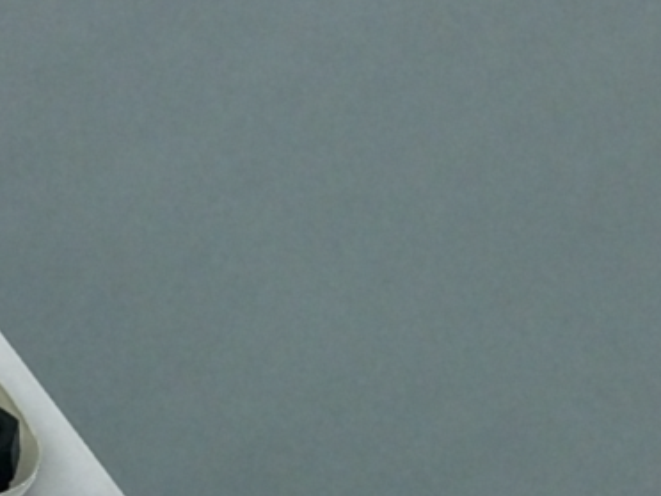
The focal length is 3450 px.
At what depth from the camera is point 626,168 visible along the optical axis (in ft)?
12.876

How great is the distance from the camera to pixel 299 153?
3.932 m

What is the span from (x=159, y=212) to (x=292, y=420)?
34.8 cm

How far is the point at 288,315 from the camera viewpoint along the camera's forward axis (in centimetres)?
374.8

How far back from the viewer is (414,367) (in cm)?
369.6

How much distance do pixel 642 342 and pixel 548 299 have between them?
0.118 metres

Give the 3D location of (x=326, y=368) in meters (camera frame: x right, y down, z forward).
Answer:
(-0.005, 0.129, 3.692)

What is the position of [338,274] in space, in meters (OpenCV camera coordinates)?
(0.009, 0.029, 3.794)

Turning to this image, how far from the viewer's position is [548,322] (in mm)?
3747

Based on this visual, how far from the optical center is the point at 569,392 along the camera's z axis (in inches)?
144.64

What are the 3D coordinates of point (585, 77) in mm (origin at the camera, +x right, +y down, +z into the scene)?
(298, -200, 4034)

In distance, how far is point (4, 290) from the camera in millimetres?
3767

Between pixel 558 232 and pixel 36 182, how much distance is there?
0.590 meters

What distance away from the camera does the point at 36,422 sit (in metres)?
2.615

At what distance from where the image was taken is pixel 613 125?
13.043 ft
